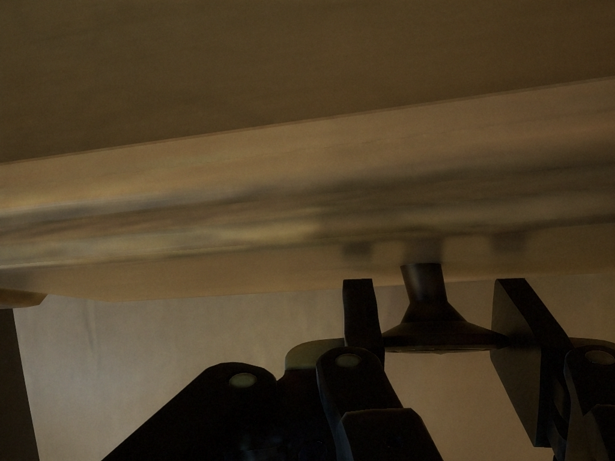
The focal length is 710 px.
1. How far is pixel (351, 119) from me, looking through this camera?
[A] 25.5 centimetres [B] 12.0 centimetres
[B] 12.0 centimetres
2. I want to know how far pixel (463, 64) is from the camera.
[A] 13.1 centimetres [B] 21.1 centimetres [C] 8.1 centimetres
[B] 21.1 centimetres
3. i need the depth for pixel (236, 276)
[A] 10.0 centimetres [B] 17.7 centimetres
[B] 17.7 centimetres
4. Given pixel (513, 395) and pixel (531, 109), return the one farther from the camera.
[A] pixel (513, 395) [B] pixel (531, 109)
[A] pixel (513, 395)
